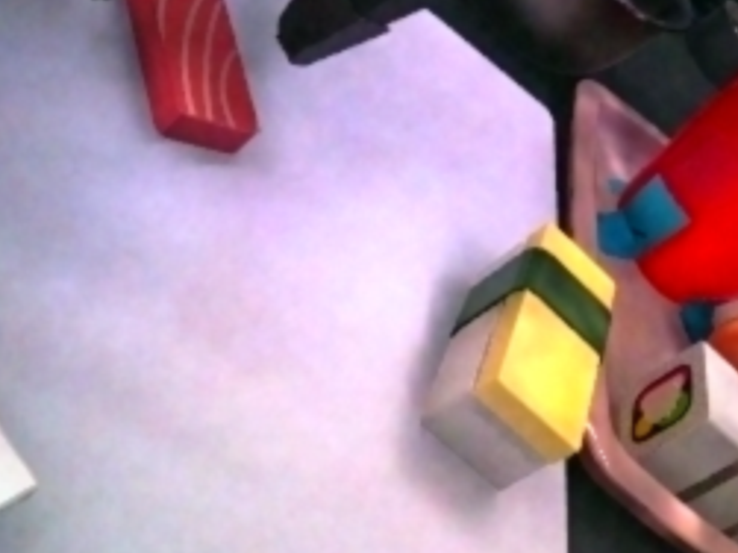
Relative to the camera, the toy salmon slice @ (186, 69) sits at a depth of 11.9 inches.
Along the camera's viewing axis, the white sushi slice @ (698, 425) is 13.5 inches out.
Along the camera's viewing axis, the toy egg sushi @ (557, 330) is 12.3 inches out.
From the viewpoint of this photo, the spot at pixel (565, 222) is 17.3 inches away.
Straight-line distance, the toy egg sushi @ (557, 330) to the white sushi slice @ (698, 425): 2.6 inches.
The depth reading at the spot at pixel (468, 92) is 16.7 inches.
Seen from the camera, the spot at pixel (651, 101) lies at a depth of 22.5 inches.
